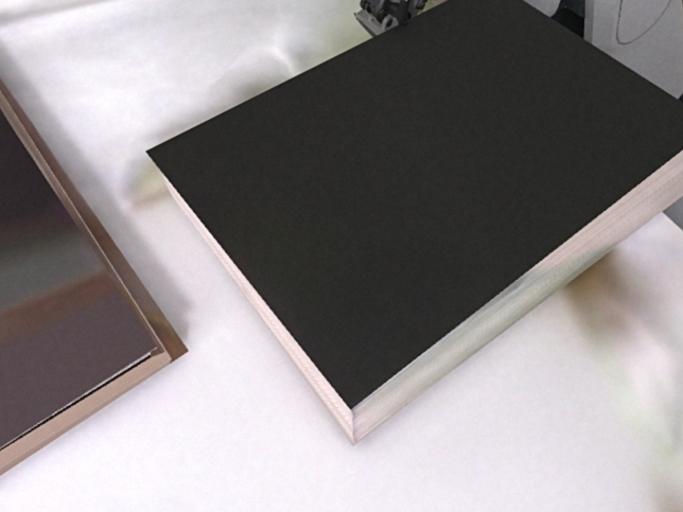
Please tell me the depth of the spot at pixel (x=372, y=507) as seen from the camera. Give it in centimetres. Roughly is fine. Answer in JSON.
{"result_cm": 40}
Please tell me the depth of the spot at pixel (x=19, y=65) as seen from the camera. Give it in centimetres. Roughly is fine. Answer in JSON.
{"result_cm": 61}
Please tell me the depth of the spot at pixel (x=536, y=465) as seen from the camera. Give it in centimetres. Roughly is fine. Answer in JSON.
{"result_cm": 41}
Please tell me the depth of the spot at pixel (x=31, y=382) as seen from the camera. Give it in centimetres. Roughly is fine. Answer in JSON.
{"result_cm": 40}
